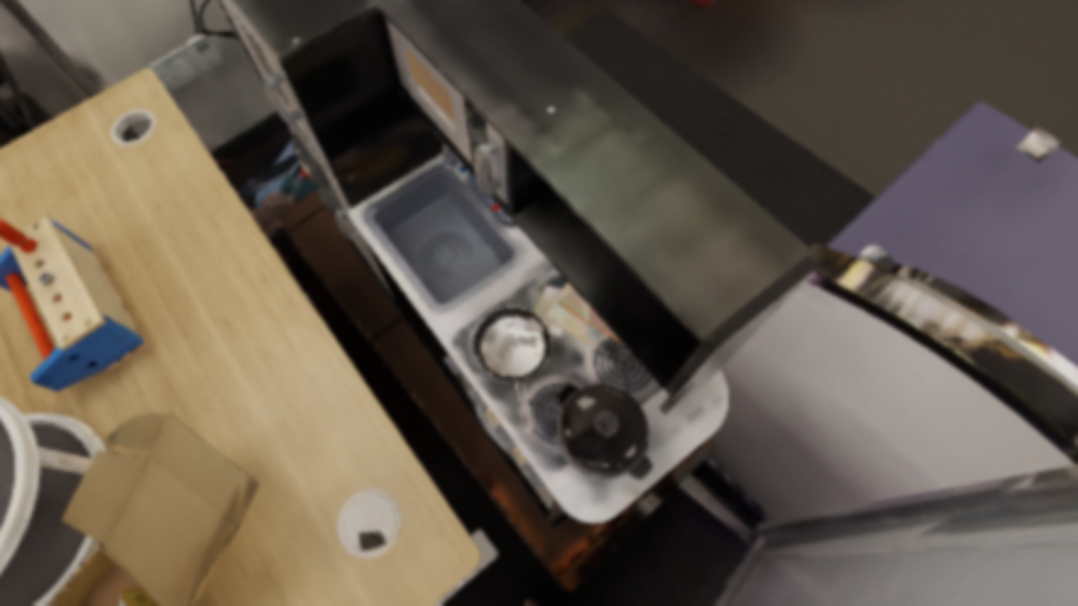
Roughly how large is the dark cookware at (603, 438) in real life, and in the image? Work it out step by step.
True size ≈ 11.6 cm
Edge pixels: (603, 384), (603, 473)
Apparent size = 473 - 384 = 89 px
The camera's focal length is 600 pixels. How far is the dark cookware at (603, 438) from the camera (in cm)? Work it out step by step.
Depth = focal length * true size / apparent size = 600 * 11.6 / 89 = 78.2 cm
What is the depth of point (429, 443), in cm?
172.8
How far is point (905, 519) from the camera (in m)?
0.903
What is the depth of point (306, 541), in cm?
86.4
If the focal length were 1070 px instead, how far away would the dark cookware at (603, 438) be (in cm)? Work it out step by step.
Depth = focal length * true size / apparent size = 1070 * 11.6 / 89 = 139.5 cm
